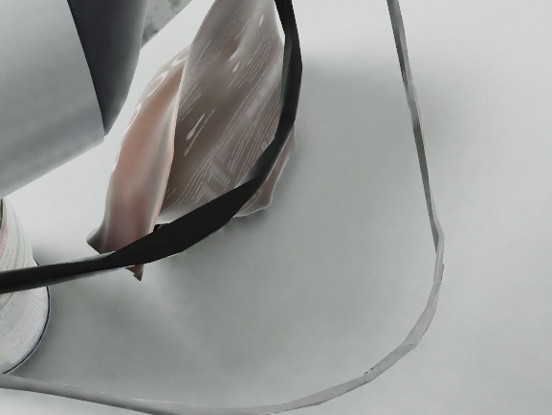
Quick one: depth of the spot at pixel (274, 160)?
52.1 centimeters
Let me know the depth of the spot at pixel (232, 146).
96.0 centimeters
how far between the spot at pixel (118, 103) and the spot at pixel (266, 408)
11.3 centimeters
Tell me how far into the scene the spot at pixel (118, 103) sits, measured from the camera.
38.7 centimeters
